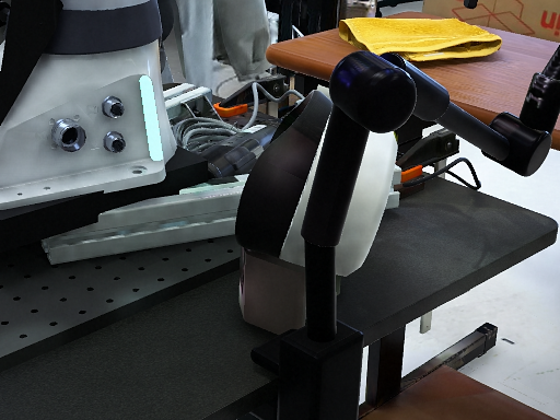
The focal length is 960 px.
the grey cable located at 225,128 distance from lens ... 1.025 m.
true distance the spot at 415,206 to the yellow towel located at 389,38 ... 0.410 m.
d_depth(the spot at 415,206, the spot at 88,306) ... 0.221 m.
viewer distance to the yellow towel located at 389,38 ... 1.294 m.
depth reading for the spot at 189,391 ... 0.658 m.
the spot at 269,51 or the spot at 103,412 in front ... The spot at 103,412.
